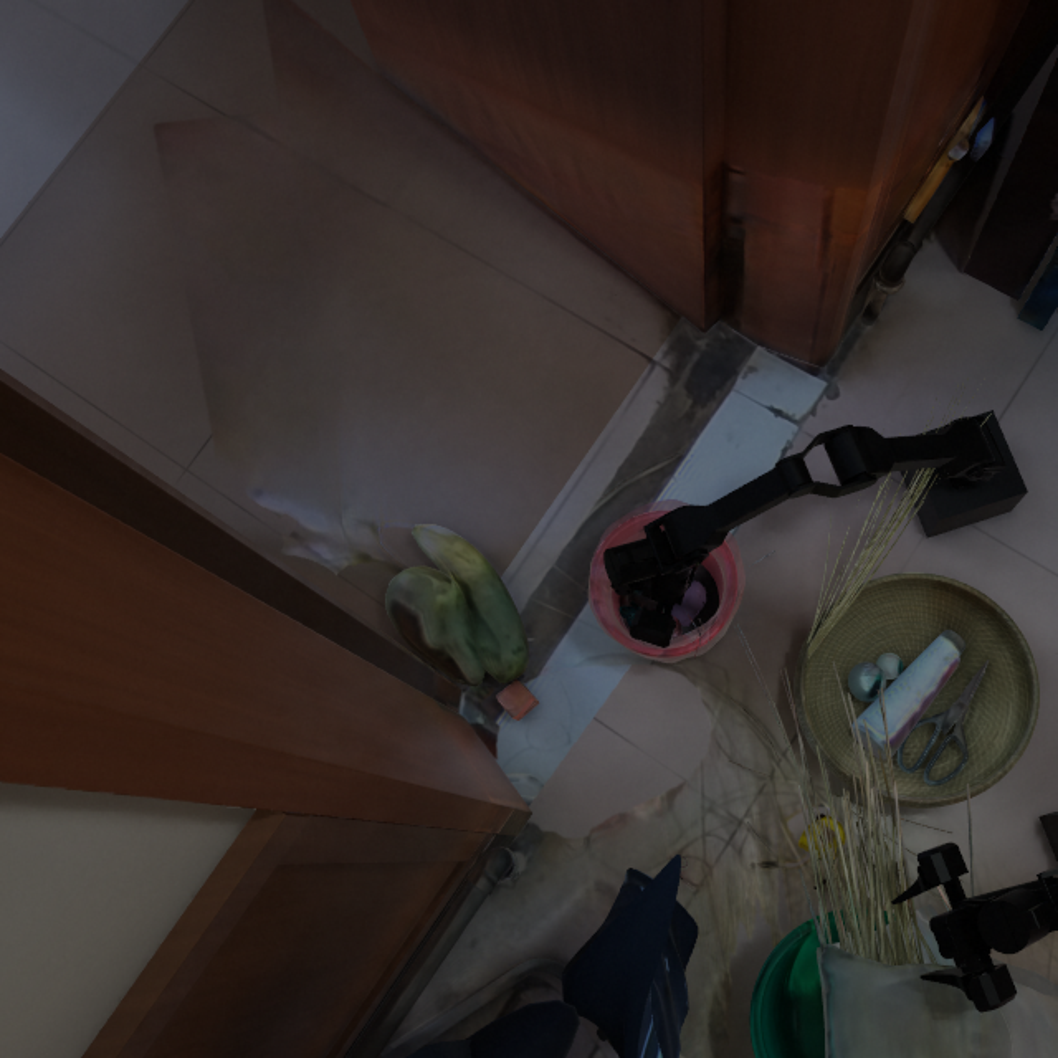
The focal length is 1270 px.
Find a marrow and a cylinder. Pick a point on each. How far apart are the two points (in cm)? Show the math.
Marrow: pixel (442, 617), depth: about 205.8 cm
Cylinder: pixel (951, 645), depth: about 195.2 cm
Offset in the image plane: about 78.8 cm
Depth offset = 205.8 - 195.2 = 10.6 cm
Straight-line distance = sqrt(offset in the image plane^2 + depth offset^2) = sqrt(78.8^2 + 10.6^2) = 79.5 cm
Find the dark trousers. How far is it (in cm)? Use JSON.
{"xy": [640, 1007], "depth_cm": 132.7}
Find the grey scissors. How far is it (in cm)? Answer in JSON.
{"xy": [961, 705], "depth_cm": 194.8}
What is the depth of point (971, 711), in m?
1.97
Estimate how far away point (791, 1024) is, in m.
1.76
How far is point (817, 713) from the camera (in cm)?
197.7
